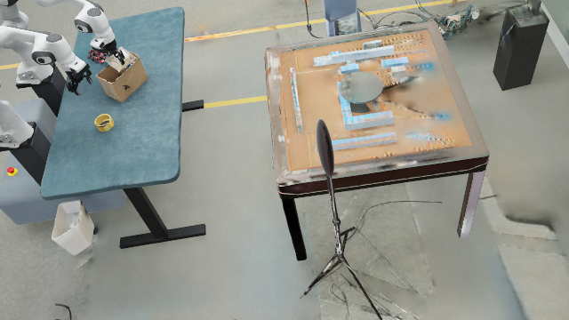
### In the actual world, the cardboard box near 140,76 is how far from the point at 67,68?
0.54m

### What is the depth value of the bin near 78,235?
3.24m

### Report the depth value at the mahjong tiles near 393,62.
2.89m

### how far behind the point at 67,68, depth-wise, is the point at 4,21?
0.40m

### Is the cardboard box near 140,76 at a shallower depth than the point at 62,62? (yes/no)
No

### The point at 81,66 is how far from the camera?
2.58m

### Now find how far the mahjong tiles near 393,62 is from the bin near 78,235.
2.11m

